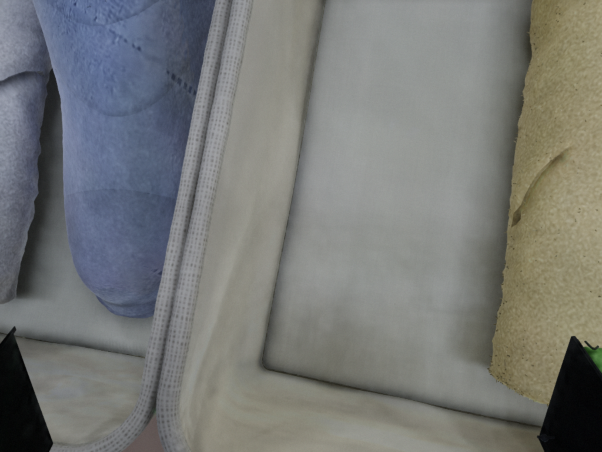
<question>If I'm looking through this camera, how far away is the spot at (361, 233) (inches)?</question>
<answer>11.2 inches</answer>
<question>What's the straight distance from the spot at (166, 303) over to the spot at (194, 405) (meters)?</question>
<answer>0.044 meters</answer>
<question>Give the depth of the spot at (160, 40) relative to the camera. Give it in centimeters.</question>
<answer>19.6 centimeters</answer>
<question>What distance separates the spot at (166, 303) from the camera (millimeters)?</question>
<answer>152 millimeters</answer>
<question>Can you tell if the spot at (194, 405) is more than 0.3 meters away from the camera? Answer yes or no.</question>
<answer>no</answer>
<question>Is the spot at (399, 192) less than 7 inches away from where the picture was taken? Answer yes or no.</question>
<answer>no</answer>
